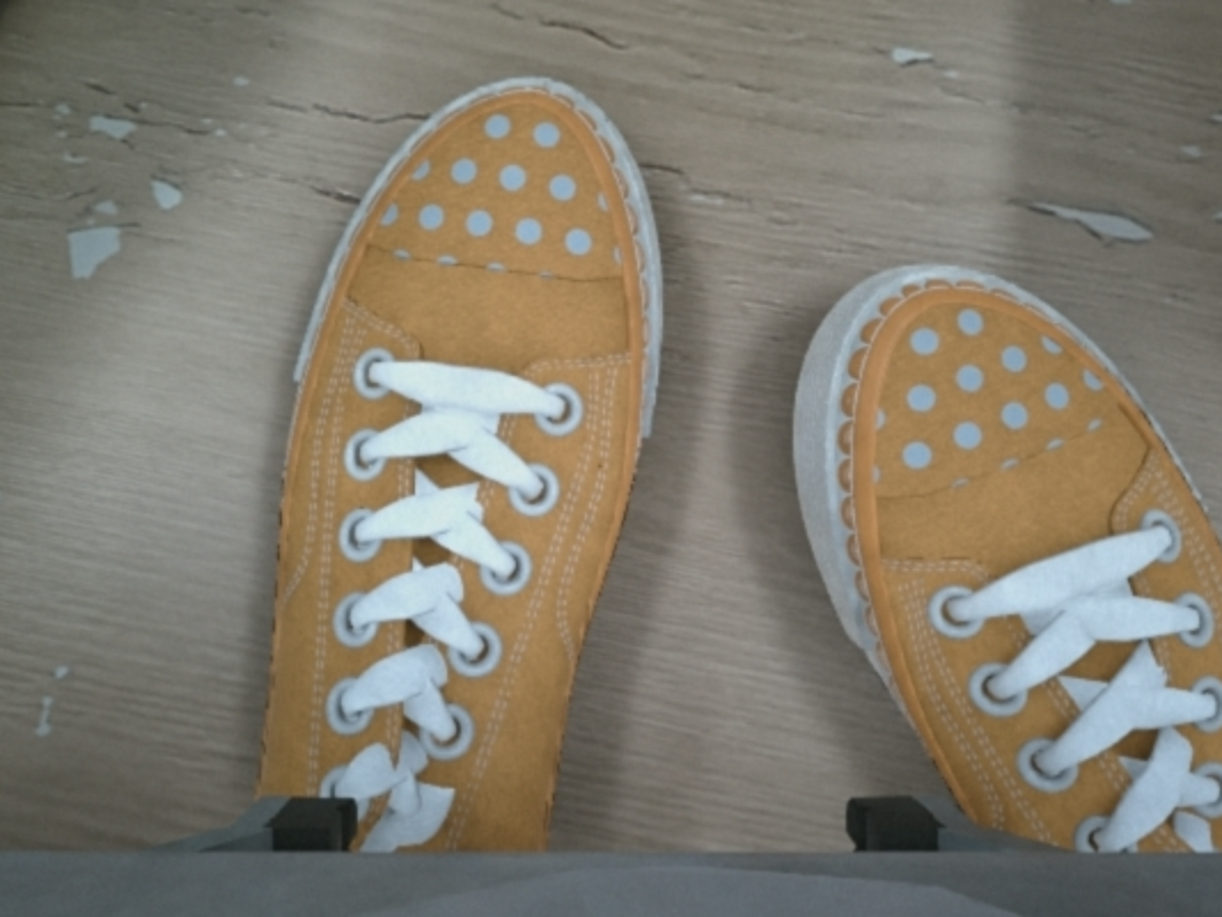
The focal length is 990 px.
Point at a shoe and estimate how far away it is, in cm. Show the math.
Position in the image: (1023, 544)
Edges: (869, 658), (1208, 518)
Apparent size = sqrt((1208 - 869)^2 + (658 - 518)^2) = 367 px
True size ≈ 8.1 cm
Distance from the camera = focal length * true size / apparent size = 990 * 8.1 / 367 = 21.9 cm
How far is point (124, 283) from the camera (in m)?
0.268
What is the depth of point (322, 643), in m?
0.213
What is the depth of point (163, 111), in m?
0.271
